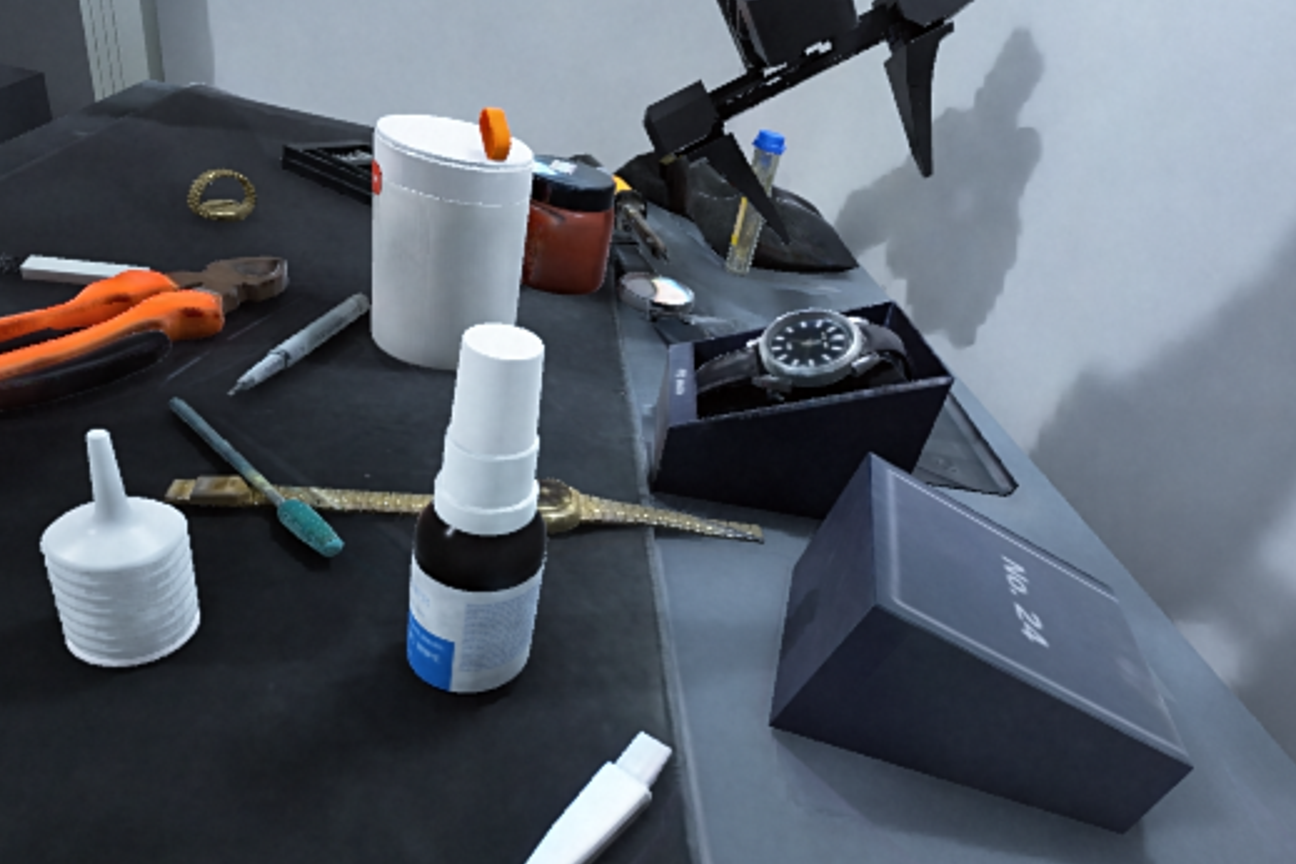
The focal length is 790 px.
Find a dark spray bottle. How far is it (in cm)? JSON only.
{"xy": [475, 550], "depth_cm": 19.7}
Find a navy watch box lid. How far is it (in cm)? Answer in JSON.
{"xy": [920, 635], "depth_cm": 21.9}
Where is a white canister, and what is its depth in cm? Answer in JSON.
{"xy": [425, 228], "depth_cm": 32.8}
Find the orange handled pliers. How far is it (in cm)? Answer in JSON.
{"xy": [136, 298], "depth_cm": 32.5}
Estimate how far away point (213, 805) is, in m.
0.182
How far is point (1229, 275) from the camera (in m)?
0.355
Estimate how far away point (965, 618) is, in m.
0.232
